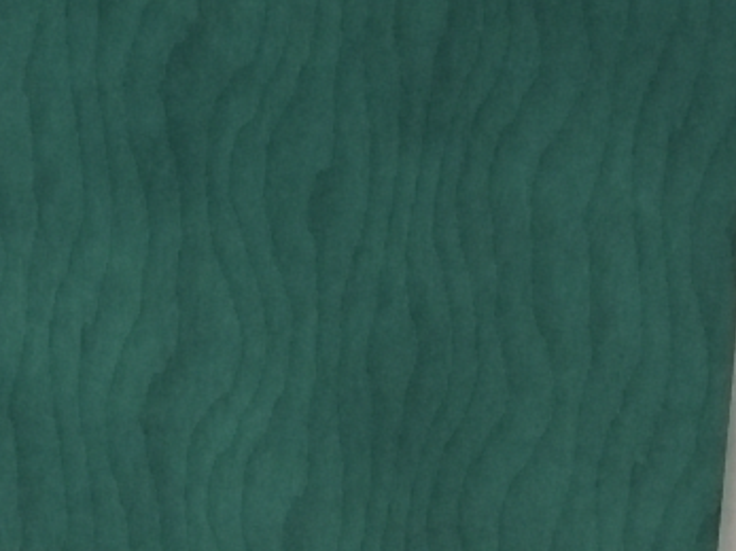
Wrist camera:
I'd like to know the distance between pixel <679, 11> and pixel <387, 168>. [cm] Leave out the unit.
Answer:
6.0
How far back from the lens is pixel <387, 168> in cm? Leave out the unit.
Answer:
19.8
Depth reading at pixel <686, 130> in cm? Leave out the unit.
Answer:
19.8
